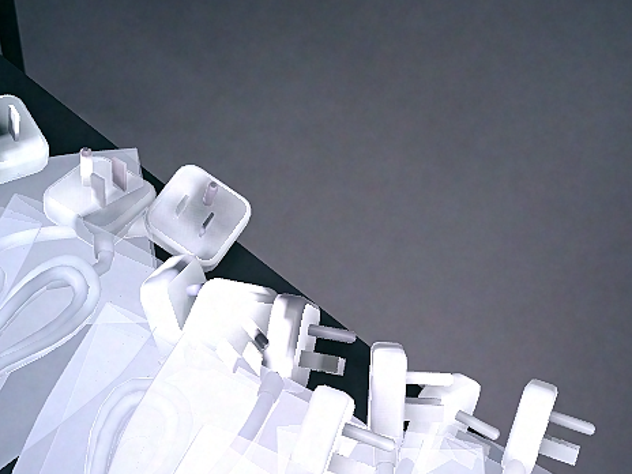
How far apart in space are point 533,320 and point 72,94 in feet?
1.94

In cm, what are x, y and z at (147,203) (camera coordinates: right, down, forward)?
(-7.0, -1.4, 47.1)

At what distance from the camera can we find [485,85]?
4.569 ft

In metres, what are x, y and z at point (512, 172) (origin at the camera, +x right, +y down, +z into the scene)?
(0.238, -0.078, 1.358)

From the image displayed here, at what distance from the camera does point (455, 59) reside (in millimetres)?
1398

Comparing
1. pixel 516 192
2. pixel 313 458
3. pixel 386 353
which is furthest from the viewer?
pixel 516 192

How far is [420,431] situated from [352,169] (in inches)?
35.28

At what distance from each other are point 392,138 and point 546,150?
0.633 feet

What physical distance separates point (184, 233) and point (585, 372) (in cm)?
90.8

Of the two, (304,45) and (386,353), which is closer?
(386,353)

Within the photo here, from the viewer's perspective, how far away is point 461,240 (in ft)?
4.33

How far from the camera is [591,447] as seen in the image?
49.55 inches

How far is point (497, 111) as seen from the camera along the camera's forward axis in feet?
4.54

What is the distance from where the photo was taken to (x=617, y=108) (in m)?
1.41

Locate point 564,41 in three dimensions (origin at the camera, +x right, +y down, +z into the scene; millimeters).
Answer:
(318, -250, 1431)

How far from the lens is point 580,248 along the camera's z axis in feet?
4.39

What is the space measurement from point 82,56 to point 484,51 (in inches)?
19.36

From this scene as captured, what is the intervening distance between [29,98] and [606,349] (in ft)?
3.10

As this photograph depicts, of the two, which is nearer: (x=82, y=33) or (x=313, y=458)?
(x=313, y=458)

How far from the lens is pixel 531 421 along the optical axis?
44.5cm

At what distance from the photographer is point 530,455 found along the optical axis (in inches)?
17.50

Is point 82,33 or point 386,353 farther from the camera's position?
point 82,33

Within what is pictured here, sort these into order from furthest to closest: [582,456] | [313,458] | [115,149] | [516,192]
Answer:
1. [516,192]
2. [582,456]
3. [115,149]
4. [313,458]
